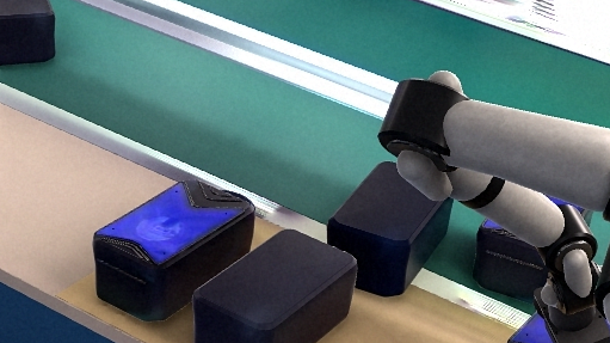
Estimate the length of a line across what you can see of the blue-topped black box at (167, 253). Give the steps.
Actual span ~ 27.4 cm
Endpoints: (96, 296), (252, 202)
Apparent span = sqrt((252 - 96)**2 + (296 - 202)**2) = 182 px
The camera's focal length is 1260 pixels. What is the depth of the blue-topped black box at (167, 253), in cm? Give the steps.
Depth = focal length * actual span / apparent span = 1260 * 27.4 / 182 = 189.7 cm
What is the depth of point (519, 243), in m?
1.931
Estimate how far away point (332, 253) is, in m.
1.852
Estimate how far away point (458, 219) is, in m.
2.163
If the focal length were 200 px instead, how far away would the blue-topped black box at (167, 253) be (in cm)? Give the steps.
Depth = focal length * actual span / apparent span = 200 * 27.4 / 182 = 30.1 cm
